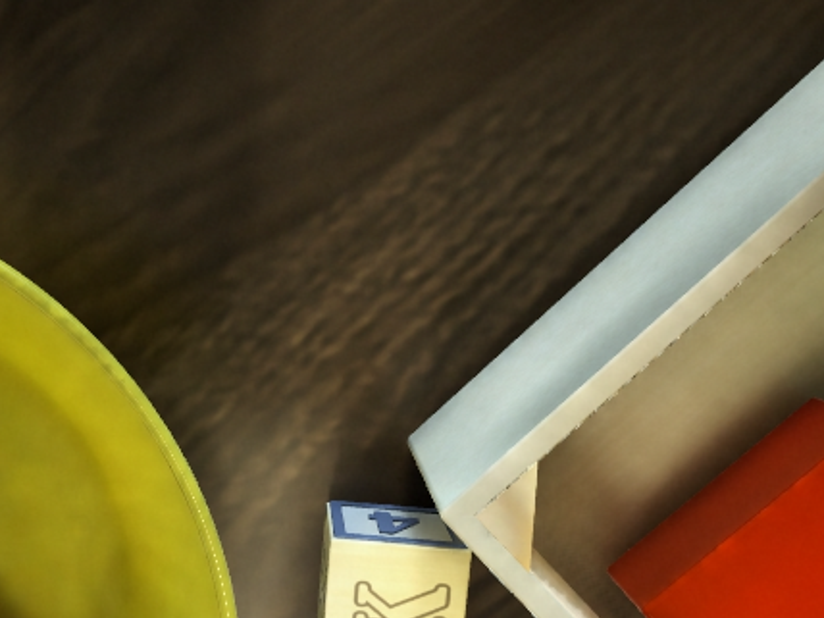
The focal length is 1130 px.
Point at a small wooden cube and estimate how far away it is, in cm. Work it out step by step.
Location: (374, 607)
Endpoints: (319, 583), (467, 596)
Apparent size = sqrt((467 - 319)^2 + (596 - 583)^2) = 149 px
True size ≈ 3.2 cm
Distance from the camera = focal length * true size / apparent size = 1130 * 3.2 / 149 = 24.3 cm
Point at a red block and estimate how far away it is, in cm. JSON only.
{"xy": [792, 501], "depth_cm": 22.5}
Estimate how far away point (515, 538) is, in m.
0.198
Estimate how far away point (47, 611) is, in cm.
26.3
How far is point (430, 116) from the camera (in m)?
0.245
